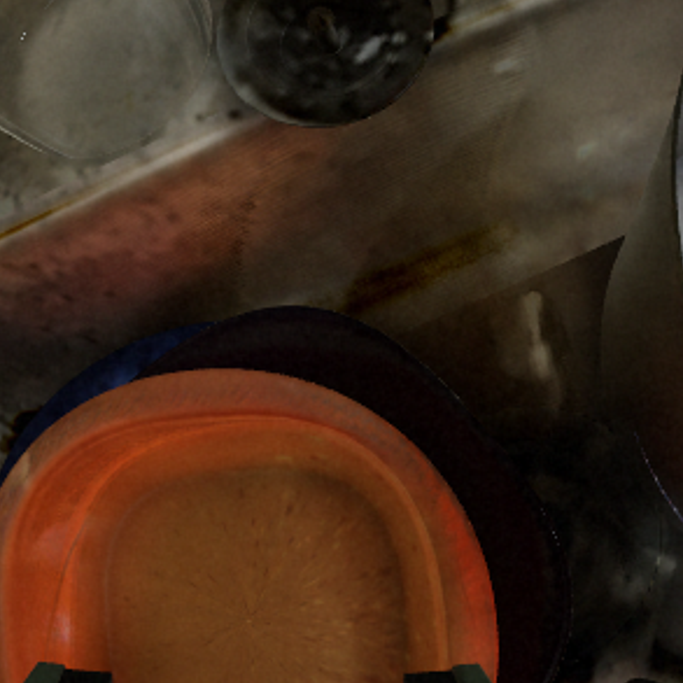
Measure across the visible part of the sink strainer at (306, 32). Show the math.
Physical size ≈ 5.6 cm
Edges: (217, 32), (432, 32)
Size in pixels = 432 − 217 = 215 px
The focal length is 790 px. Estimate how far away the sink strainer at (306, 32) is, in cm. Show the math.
Depth = focal length × physical size ÷ size in pixels = 790 × 5.6 ÷ 215 = 20.6 cm
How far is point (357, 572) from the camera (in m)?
0.242
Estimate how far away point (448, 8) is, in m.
0.200
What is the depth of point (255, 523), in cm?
25.6
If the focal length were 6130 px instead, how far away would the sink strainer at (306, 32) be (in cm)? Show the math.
Depth = focal length × physical size ÷ size in pixels = 6130 × 5.6 ÷ 215 = 159.7 cm
